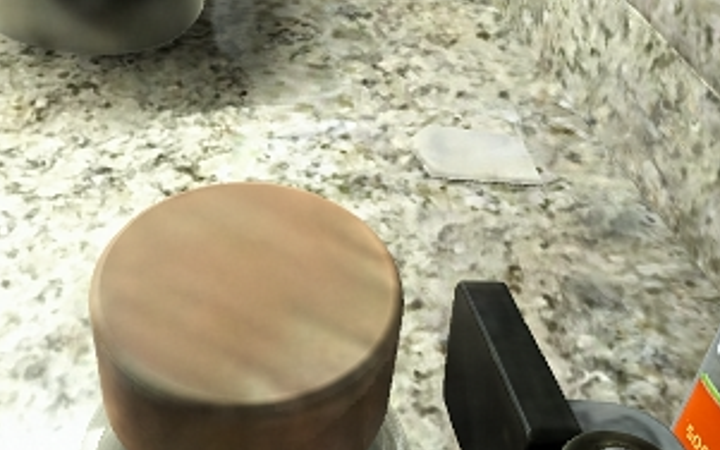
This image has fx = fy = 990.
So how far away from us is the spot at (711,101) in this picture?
0.462 metres.
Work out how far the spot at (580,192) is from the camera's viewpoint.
0.523 metres.
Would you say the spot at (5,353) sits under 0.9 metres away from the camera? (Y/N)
Y.
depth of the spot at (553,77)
0.592 metres.
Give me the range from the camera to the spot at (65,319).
0.432 metres.
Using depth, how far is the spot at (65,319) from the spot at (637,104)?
0.298 metres.
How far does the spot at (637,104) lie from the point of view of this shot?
0.516 metres.
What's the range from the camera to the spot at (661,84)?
0.495 metres.
